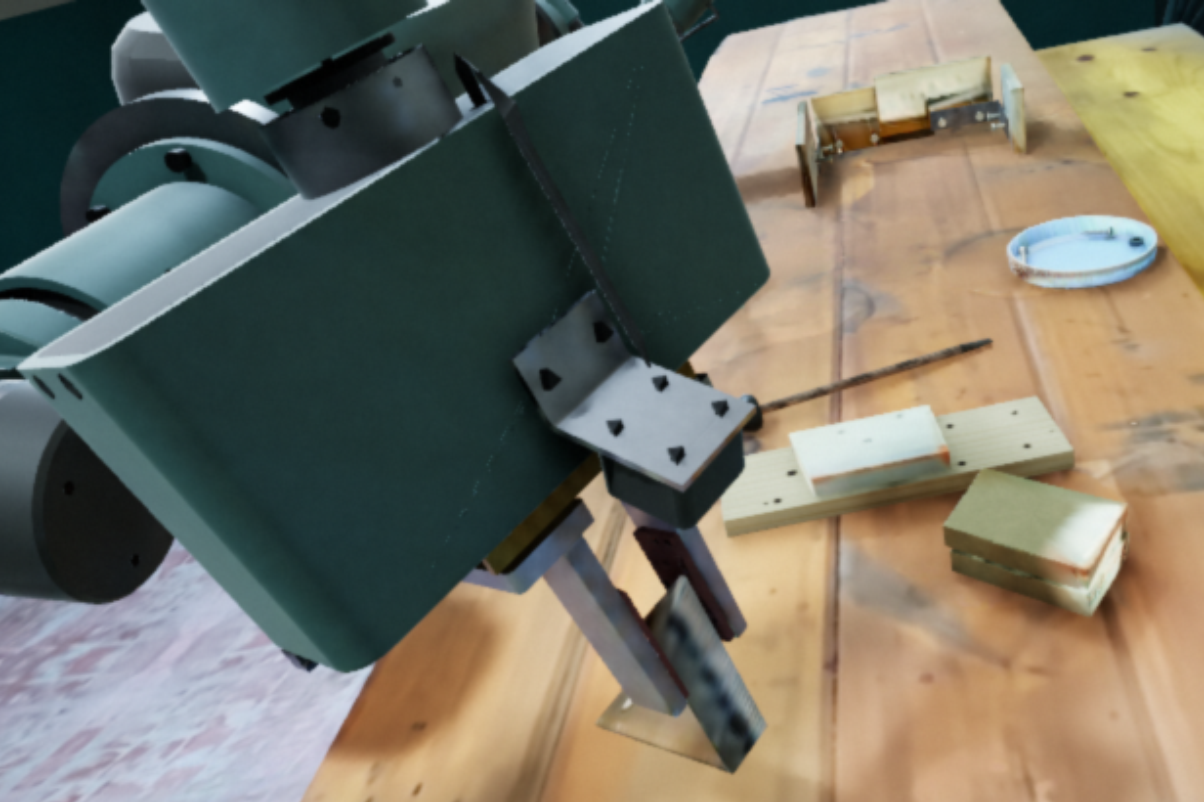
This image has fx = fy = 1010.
[request] Which is nearer to us in this shot, the long pale plank at pixel (984,435) or the shallow round dish at pixel (1077,263)? Answer in a sentence.
[reply] Measured from the camera, the closer of the long pale plank at pixel (984,435) and the shallow round dish at pixel (1077,263) is the long pale plank.
[request] What's the span of the small pale wooden block at pixel (841,448) along its longest direction? Answer in a sentence.
[reply] At full length, the small pale wooden block at pixel (841,448) measures close to 75mm.
[request] How far does the camera sit from the small pale wooden block at pixel (841,448)? Answer in a sentence.
[reply] The small pale wooden block at pixel (841,448) sits 520mm from the camera.
